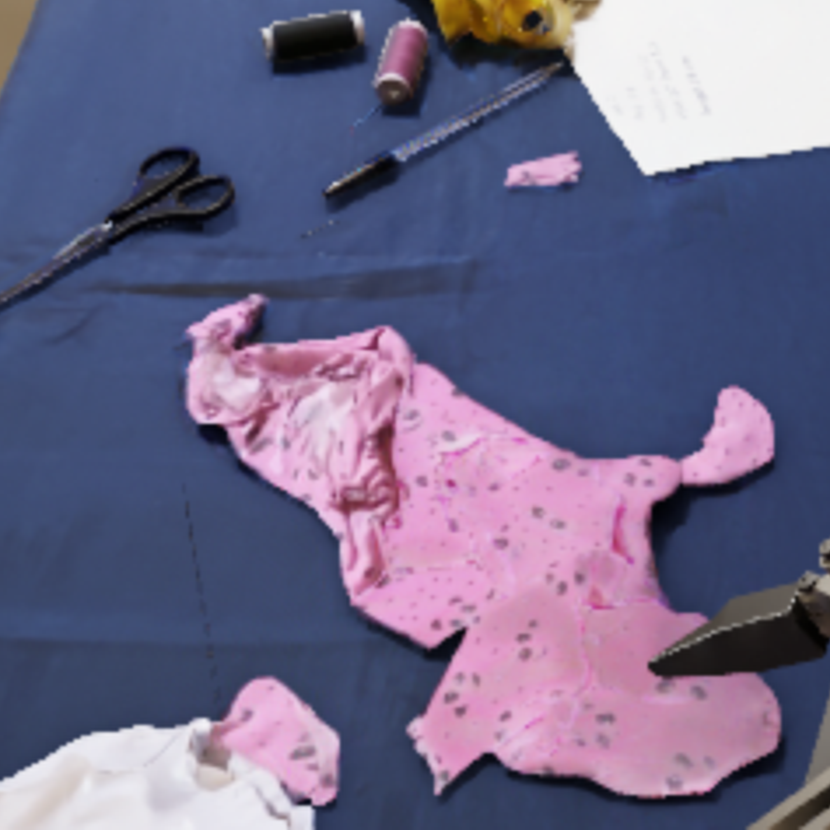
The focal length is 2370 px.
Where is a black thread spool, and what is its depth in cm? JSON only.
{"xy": [295, 36], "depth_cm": 130.5}
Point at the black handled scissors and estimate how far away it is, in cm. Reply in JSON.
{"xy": [169, 183], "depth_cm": 122.8}
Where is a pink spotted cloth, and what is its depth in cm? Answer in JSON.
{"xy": [548, 579], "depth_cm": 102.0}
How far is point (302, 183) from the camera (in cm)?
124.0
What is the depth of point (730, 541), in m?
1.048
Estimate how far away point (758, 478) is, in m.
1.076
